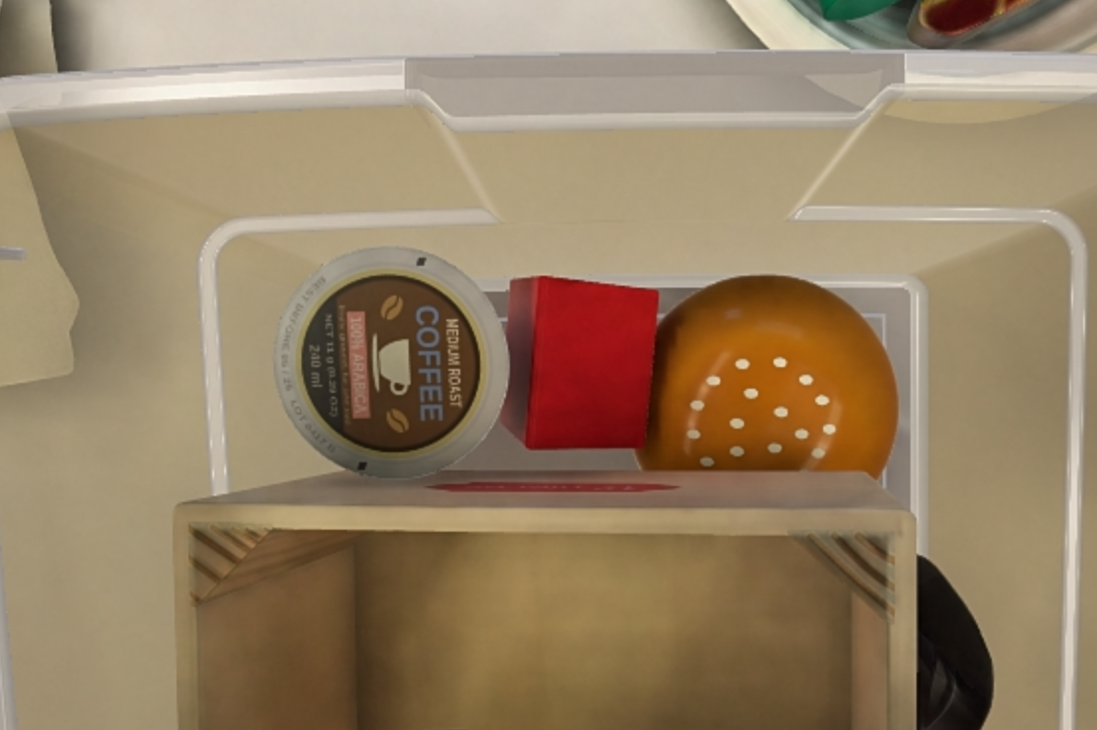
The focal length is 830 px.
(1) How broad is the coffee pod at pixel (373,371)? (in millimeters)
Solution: 51mm
